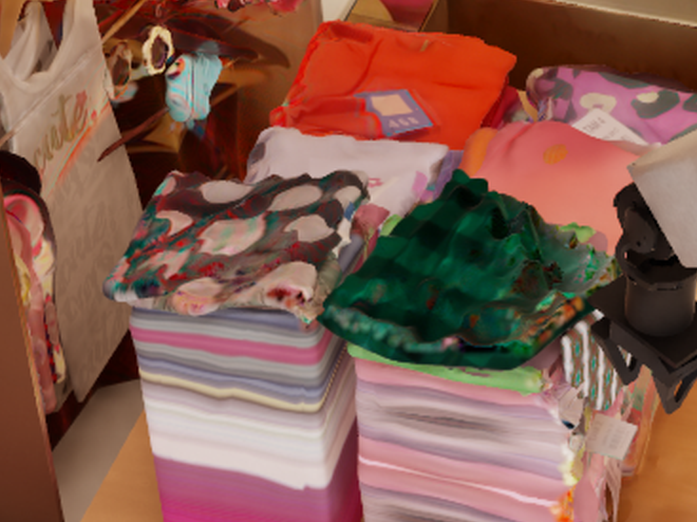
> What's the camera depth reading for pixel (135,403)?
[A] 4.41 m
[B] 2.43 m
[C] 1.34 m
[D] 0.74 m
[A]
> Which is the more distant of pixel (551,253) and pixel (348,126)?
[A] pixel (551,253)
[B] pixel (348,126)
[B]
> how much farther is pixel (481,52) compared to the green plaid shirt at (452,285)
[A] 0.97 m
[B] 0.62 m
[B]
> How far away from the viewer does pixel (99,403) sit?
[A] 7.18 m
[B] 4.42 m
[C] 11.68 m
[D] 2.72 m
[B]
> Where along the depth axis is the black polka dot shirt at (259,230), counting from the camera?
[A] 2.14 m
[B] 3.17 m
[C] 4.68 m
[B]
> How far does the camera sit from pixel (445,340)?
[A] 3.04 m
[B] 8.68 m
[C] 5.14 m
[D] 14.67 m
[A]
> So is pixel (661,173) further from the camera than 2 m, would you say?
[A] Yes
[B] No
[A]
